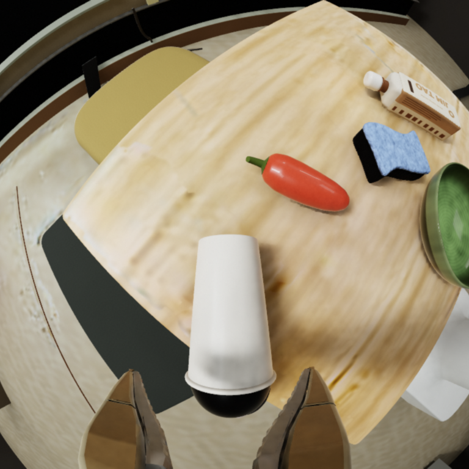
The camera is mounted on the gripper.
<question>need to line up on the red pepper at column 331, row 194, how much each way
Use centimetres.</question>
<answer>right 12.1 centimeters and up 14.7 centimeters</answer>
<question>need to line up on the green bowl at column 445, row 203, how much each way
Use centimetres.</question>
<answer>right 35.7 centimeters and up 15.3 centimeters</answer>
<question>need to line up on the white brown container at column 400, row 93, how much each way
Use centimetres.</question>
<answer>right 28.1 centimeters and up 32.8 centimeters</answer>
